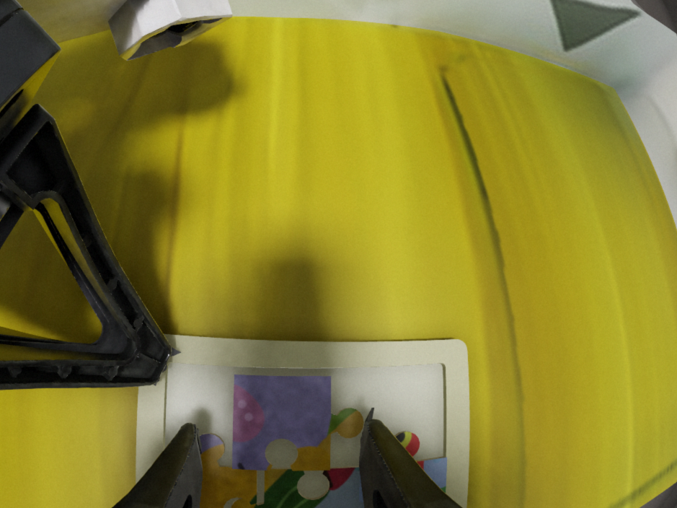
**State the gripper-frame displacement from the fingertips to pixel <134, 34>. (in centimetres)**
The move that takes the tool tip to pixel <134, 34>, in its own frame, is 4.1 cm left, 10.5 cm up and 4.0 cm forward.

**Please estimate the fingertips' distance from pixel <432, 346>. (in centimetres)**
Pixel <432, 346> is located 5.6 cm from the end effector's fingertips.

**If the gripper were to line up with pixel <72, 6>, would it shift left or right?**
In the photo, pixel <72, 6> is found to the left of the gripper.

**How much farther forward along the gripper's axis is pixel <72, 6> than the fingertips? (in centimetres)**
To be level with pixel <72, 6>, the gripper must still advance 2.5 cm.

